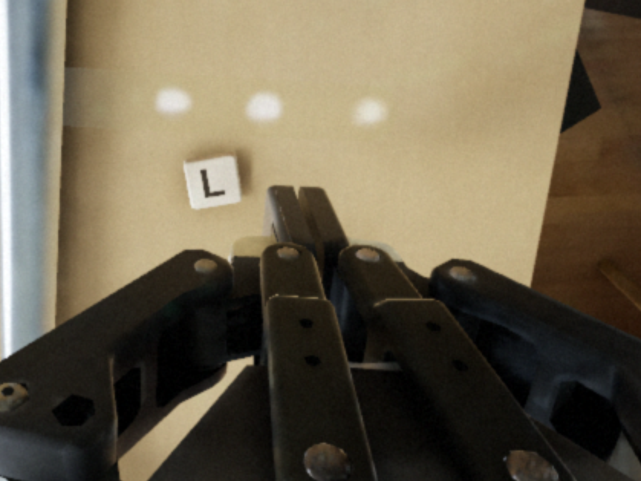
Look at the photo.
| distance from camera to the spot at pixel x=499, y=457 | 83 mm |
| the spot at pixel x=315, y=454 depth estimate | 76 mm |
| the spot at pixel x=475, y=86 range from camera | 213 mm |
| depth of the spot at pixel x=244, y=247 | 138 mm |
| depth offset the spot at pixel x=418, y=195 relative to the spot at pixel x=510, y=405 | 138 mm |
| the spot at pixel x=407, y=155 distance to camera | 221 mm |
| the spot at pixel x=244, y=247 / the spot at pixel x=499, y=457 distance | 72 mm |
